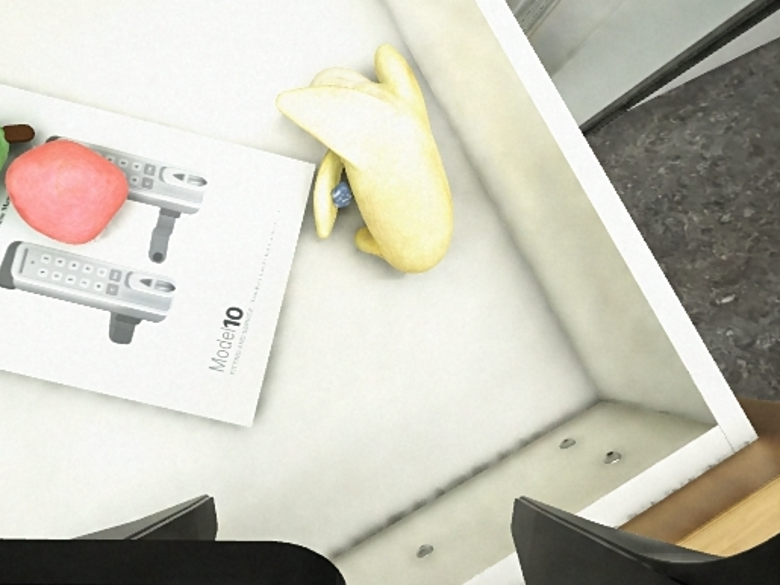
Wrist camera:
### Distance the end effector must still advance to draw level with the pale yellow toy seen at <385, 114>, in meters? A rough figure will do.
0.19 meters

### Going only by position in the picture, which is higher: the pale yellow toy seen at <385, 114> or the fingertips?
the pale yellow toy seen at <385, 114>

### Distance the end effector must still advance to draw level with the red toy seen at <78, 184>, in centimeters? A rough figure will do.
16 centimeters

